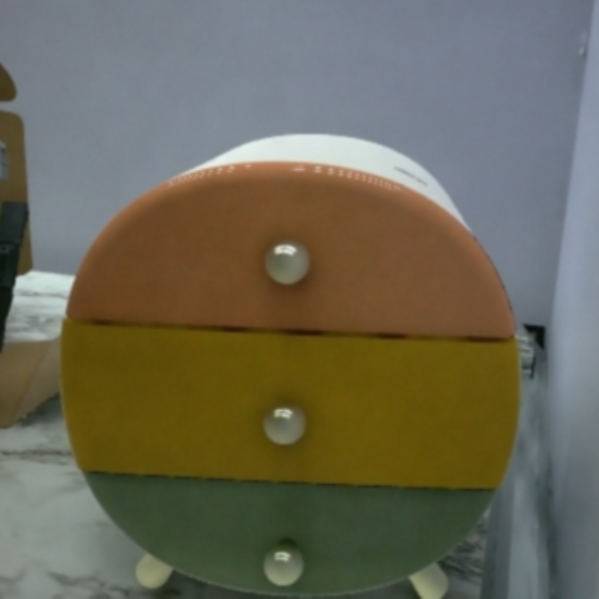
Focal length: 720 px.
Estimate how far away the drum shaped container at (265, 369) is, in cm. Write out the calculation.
Actual size ≈ 22.7 cm
Edge pixels: (58, 359), (519, 369)
Apparent size = √((519 − 58)² + (369 − 359)²) = 461 px
Depth = focal length × actual size / apparent size = 720 × 22.7 / 461 = 35.5 cm
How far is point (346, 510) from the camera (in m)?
0.380
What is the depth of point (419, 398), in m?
0.358
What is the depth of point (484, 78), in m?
0.801
